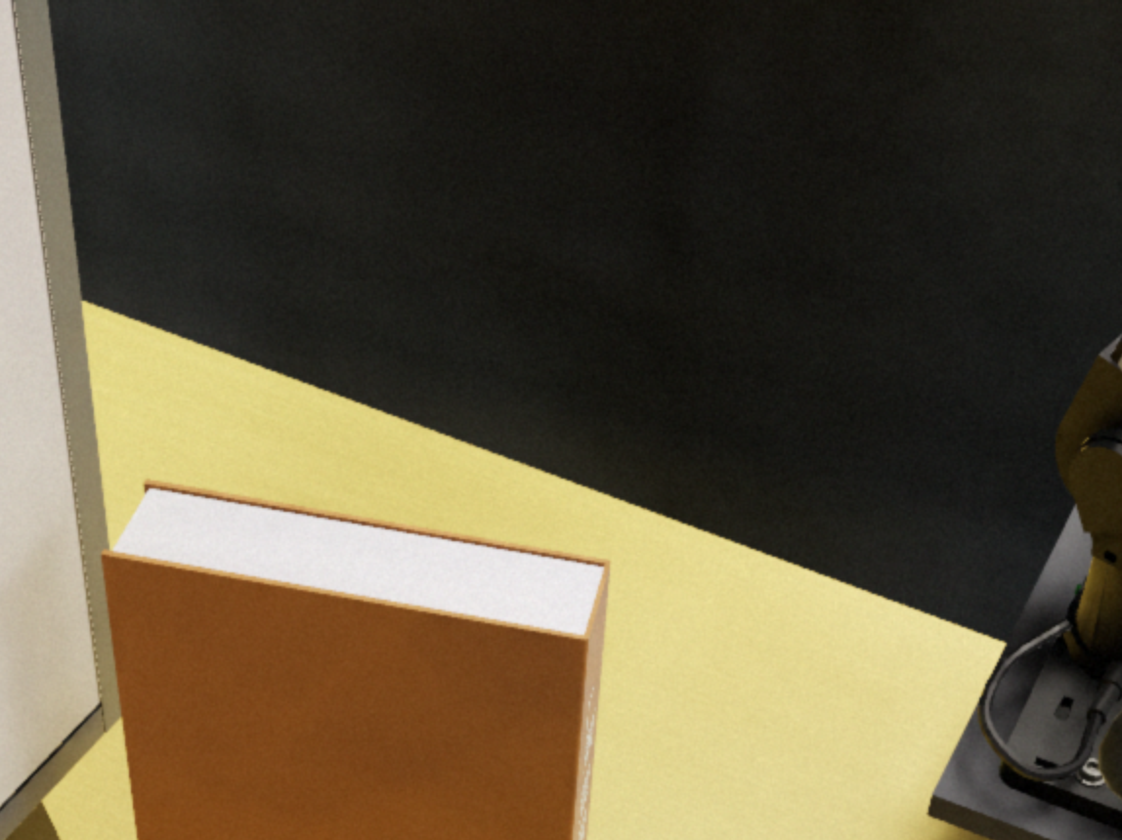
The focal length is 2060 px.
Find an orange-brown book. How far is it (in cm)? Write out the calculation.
Position in the image: (313, 702)
Edge pixels: (127, 755), (586, 835)
Apparent size = √((586 - 127)² + (835 - 755)²) = 466 px
Physical size ≈ 16.9 cm
Depth = focal length × physical size / apparent size = 2060 × 16.9 / 466 = 74.7 cm
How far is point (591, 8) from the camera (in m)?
1.44
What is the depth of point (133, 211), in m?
1.77
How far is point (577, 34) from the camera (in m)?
1.45
